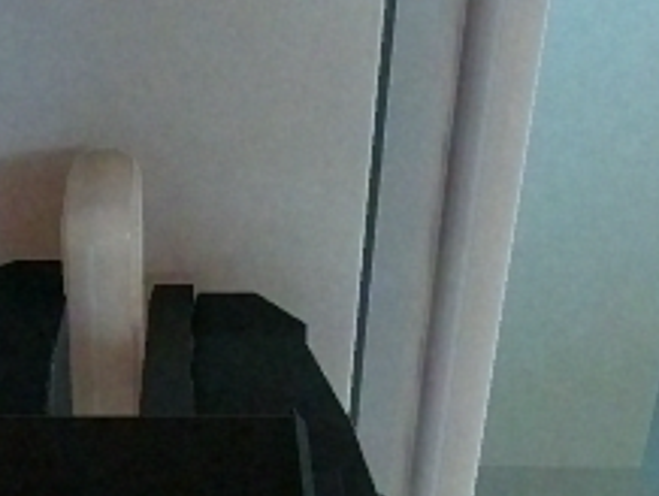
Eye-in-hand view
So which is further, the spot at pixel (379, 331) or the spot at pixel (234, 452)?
the spot at pixel (379, 331)
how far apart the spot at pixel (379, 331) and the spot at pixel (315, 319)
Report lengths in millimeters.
around 71 mm
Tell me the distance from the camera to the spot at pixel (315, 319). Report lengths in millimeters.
around 154 mm
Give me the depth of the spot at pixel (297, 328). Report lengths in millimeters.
around 140 mm
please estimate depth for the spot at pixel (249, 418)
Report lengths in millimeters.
around 77 mm
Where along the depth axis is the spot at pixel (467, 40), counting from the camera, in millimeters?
around 199 mm
